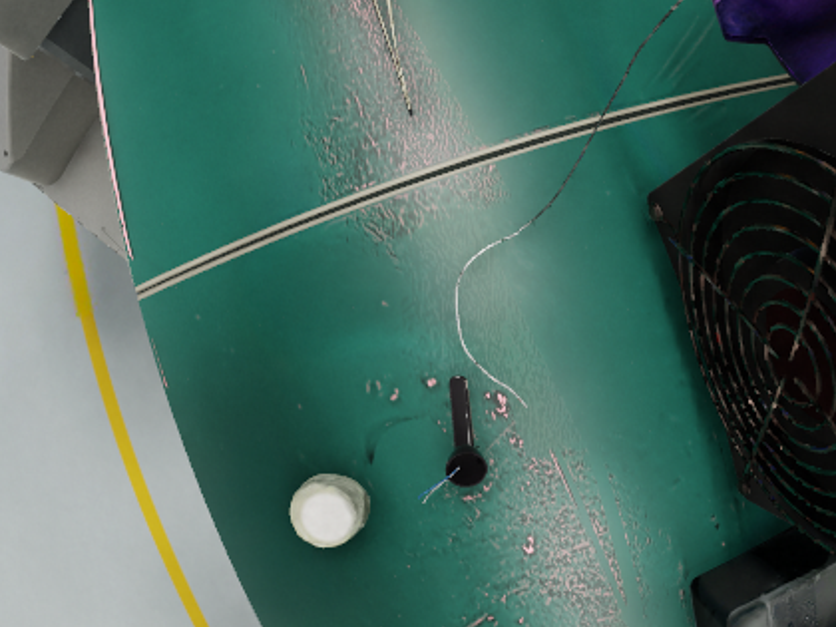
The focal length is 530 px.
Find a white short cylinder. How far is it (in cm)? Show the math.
Position in the image: (337, 520)
Endpoints: (303, 483), (355, 535)
Size in the image = sqrt((355 - 303)^2 + (535 - 483)^2) = 74 px
Actual size ≈ 2.4 cm
Depth = focal length * actual size / size in the image = 530 * 2.4 / 74 = 17.2 cm
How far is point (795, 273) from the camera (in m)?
0.109
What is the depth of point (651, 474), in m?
0.175
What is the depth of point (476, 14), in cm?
17.6
